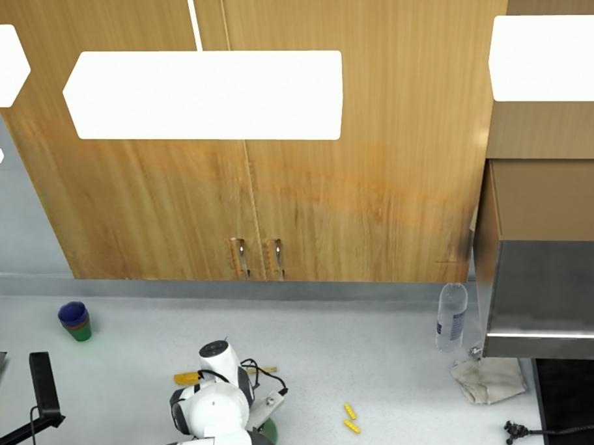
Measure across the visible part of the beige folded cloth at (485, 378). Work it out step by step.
Actual size ≈ 17.6 cm
Edges: (459, 386), (520, 369)
Size in pixels = √((520 − 459)² + (386 − 369)²) = 63 px
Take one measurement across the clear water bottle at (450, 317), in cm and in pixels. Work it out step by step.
Actual size ≈ 7.2 cm
Edges: (437, 316), (464, 319)
Size in pixels = √((464 − 437)² + (319 − 316)²) = 27 px
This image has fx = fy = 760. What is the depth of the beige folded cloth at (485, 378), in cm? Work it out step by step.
Depth = focal length × actual size / size in pixels = 760 × 17.6 / 63 = 212.3 cm
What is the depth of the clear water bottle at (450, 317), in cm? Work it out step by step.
Depth = focal length × actual size / size in pixels = 760 × 7.2 / 27 = 202.7 cm
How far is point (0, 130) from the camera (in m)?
1.878
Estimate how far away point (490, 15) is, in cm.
119.8
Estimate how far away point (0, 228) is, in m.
2.147
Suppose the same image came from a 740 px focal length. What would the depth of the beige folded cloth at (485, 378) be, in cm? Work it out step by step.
Depth = focal length × actual size / size in pixels = 740 × 17.6 / 63 = 206.7 cm
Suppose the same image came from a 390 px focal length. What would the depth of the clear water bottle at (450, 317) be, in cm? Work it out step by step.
Depth = focal length × actual size / size in pixels = 390 × 7.2 / 27 = 104.0 cm
